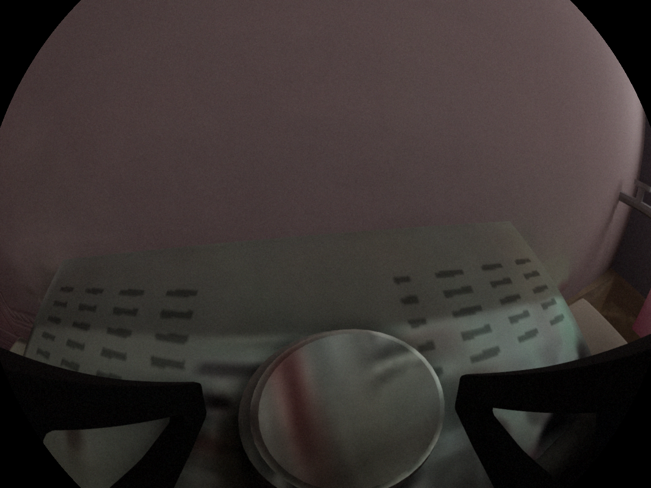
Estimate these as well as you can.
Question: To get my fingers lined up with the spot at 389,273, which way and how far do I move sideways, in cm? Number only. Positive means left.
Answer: -3.2

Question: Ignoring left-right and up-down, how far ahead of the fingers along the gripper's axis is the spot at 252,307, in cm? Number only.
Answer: 3.7

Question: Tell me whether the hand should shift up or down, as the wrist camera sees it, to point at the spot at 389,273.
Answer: up

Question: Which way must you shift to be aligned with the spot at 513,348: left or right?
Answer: right

